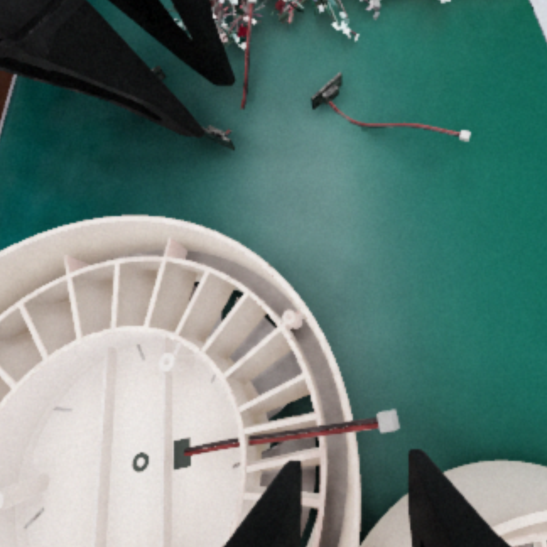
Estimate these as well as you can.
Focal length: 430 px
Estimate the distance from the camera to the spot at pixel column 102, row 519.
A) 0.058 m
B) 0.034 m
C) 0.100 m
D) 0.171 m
D)
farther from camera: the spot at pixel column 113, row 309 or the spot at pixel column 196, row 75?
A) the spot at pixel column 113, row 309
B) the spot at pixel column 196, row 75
B)
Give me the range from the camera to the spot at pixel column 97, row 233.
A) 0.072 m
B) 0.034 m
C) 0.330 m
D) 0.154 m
D)
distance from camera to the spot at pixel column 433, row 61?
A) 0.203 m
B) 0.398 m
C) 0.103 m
A)
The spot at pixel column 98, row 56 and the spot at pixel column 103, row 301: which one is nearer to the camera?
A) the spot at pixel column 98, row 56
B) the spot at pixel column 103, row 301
A)
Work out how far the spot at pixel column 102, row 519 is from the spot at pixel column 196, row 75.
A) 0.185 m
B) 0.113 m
A)
